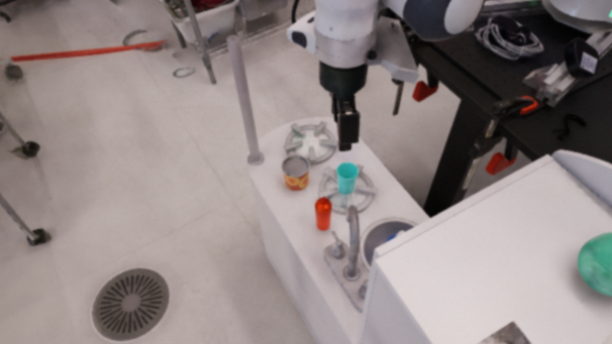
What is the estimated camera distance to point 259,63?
2.06 m

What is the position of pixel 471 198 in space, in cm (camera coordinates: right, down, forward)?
(21.0, 3.3, 55.2)

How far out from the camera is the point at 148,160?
1.70m

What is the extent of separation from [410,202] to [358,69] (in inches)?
18.41

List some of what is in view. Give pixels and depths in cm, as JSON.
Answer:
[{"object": "black curved strip", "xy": [562, 135], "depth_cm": 77.9}, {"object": "red sauce bottle", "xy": [325, 218], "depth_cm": 92.4}, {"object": "turquoise cup", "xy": [348, 176], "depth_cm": 101.5}]

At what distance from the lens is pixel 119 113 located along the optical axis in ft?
6.13

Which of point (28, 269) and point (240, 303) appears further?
point (28, 269)

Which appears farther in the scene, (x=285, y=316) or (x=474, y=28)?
(x=285, y=316)

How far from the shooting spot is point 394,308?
53.2 cm

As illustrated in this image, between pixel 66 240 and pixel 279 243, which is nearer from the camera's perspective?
pixel 279 243

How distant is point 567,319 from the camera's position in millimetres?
456

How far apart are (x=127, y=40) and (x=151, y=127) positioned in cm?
66.0

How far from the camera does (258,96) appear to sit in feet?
6.29

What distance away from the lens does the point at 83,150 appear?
5.709 feet

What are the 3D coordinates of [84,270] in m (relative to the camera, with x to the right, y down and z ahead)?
(-0.714, 0.319, 1.413)

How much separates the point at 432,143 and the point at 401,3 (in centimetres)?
124.1

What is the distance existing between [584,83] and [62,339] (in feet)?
4.87

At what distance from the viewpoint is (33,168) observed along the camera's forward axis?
1.69m
